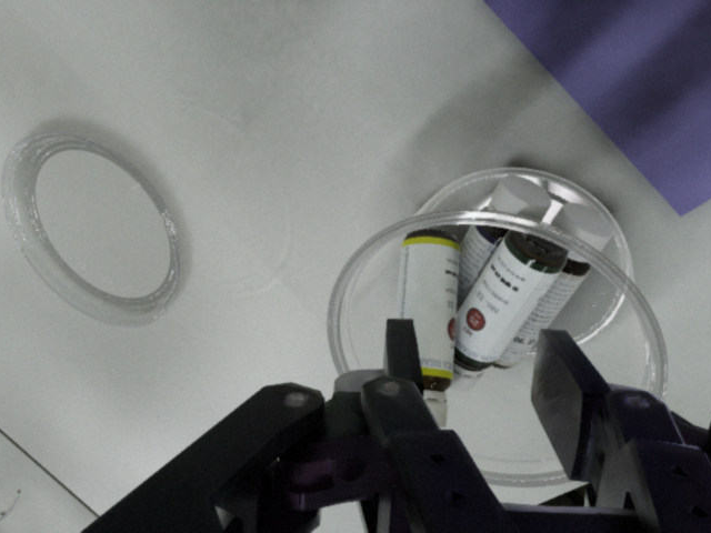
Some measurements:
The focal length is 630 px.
Input: Find the depth of the clear disc @ 116,261.
Output: approximately 372 millimetres
Input: Looking at this photo, what's the depth of the surface at 690,401?
Output: approximately 278 millimetres
Input: Estimate the distance from the camera to the surface at 50,310.
Output: approximately 424 millimetres
Input: Could you tell me how far apart the clear disc @ 116,261 and the surface at 44,26 really are?
Output: approximately 132 millimetres
Input: Straight-line distance, the surface at 617,429 to the surface at 92,422?
Output: approximately 443 millimetres
Input: Which of the surface at 92,422 and the surface at 192,318 is at the greater distance from the camera?
Output: the surface at 92,422
Input: How far off is the surface at 99,43 from the surface at 690,401?
Output: approximately 320 millimetres
